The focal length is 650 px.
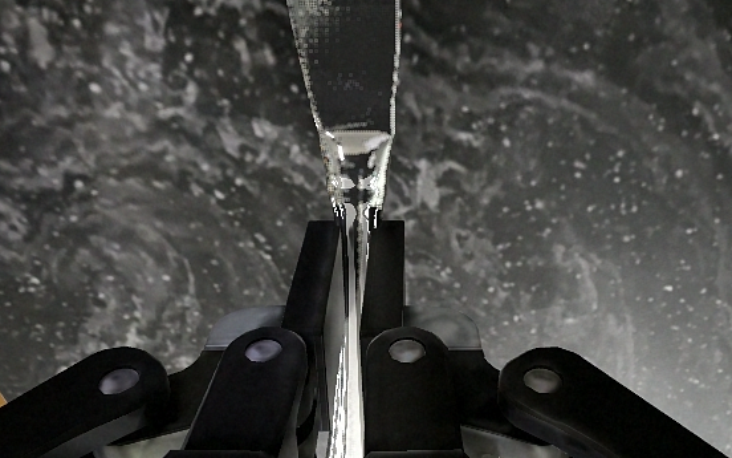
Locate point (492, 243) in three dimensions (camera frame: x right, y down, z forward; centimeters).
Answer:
(3.4, 0.4, 17.6)

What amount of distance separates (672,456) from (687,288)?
0.398 ft

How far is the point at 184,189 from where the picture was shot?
171 millimetres

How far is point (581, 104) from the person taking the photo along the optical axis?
156 mm

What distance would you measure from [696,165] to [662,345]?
0.194ft

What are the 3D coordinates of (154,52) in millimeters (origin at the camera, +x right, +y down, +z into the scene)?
(-48, -41, 153)

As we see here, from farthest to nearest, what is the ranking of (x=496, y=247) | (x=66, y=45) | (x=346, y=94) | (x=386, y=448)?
(x=496, y=247) → (x=66, y=45) → (x=346, y=94) → (x=386, y=448)

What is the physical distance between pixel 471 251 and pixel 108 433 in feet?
0.369

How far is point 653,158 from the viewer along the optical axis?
6.39 inches

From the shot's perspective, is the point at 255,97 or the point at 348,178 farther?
the point at 255,97

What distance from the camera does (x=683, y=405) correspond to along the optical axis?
0.204 metres

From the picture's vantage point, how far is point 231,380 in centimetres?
8.9

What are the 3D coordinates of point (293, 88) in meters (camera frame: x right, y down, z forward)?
(-0.017, -0.033, 0.156)

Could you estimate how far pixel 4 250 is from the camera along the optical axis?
0.595 feet

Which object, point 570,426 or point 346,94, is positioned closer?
point 570,426

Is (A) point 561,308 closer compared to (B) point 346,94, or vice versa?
(B) point 346,94

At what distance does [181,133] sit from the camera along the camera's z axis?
0.535 feet

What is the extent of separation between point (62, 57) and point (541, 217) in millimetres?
123

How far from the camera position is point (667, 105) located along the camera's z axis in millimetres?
155

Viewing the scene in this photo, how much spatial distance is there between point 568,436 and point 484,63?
97 millimetres

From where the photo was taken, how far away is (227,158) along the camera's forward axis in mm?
166

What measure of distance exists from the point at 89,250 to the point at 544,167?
12.2 cm

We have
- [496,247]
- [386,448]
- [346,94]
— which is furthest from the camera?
[496,247]
